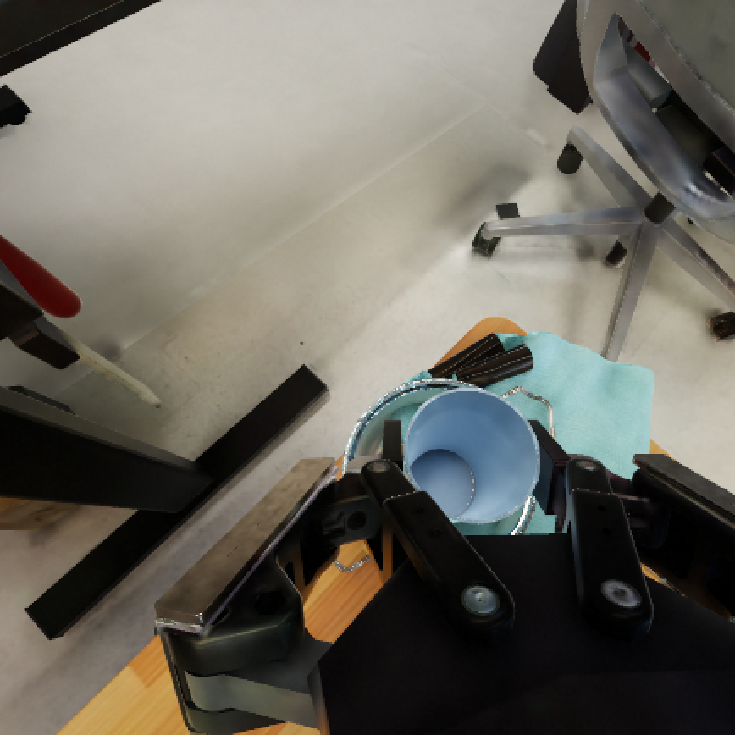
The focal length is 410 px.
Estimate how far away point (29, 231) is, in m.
0.894
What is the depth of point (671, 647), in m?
0.070
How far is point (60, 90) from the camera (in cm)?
101.6
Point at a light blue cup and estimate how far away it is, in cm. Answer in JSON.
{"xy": [488, 473], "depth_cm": 18.8}
